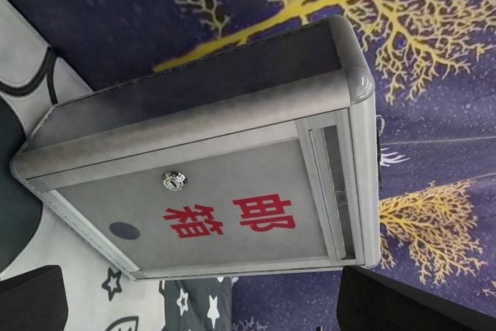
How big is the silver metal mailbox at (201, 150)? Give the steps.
Actual size ≈ 27.3 cm
Endpoints: (10, 161), (376, 140)
Apparent size = √((376 − 10)² + (161 − 140)²) = 367 px
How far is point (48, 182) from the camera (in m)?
0.269
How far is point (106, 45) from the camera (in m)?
0.331
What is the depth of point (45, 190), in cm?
27.8
